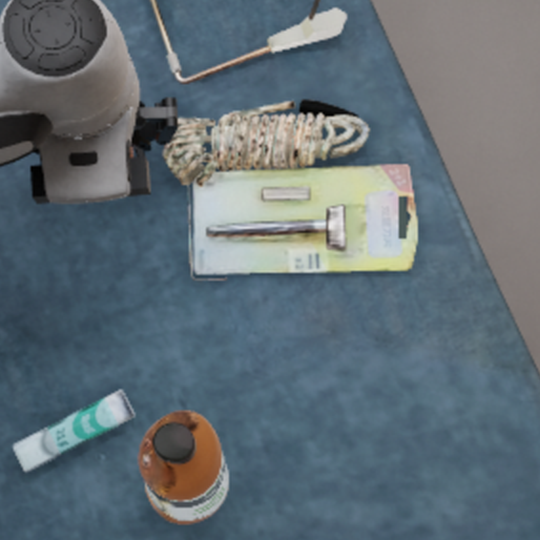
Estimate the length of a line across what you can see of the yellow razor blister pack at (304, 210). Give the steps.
Physical span ≈ 9.4 cm
Endpoints: (304, 168), (306, 272)
Span in the image = √((306 − 304)² + (272 − 168)²) = 104 px
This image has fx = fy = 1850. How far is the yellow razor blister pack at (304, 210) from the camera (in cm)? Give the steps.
Distance from the camera = focal length × physical span / span in the image = 1850 × 9.4 / 104 = 167.2 cm
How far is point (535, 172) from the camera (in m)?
2.382
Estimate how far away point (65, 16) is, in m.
1.274
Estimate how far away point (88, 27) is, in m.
1.275
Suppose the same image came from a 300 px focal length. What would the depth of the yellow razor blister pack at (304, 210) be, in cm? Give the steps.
Distance from the camera = focal length × physical span / span in the image = 300 × 9.4 / 104 = 27.1 cm
